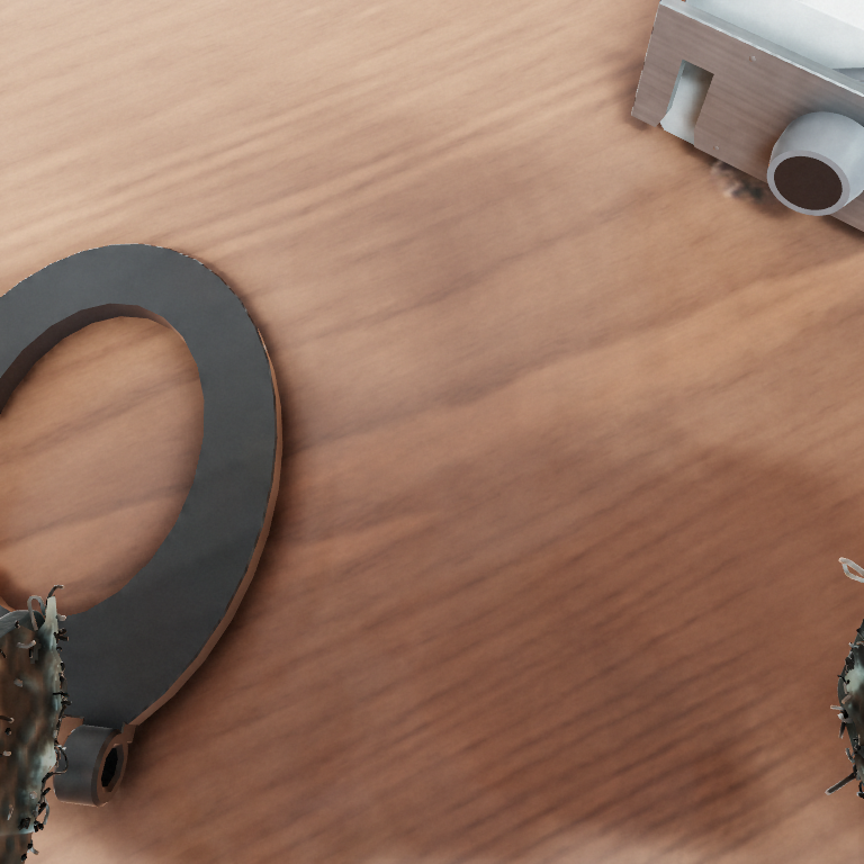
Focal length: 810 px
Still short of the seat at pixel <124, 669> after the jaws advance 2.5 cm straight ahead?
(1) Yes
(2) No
(1)
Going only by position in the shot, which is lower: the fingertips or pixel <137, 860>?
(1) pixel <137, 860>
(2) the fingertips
(1)
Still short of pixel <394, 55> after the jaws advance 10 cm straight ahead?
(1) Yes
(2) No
(1)
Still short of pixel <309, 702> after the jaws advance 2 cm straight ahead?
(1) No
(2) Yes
(2)
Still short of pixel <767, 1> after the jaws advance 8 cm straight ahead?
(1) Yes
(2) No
(1)
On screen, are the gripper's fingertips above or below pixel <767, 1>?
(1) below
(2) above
(1)
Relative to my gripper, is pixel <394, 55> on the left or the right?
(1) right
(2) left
(2)
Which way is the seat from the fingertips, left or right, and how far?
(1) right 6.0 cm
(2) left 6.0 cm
(2)
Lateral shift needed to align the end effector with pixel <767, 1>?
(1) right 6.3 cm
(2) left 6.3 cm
(1)
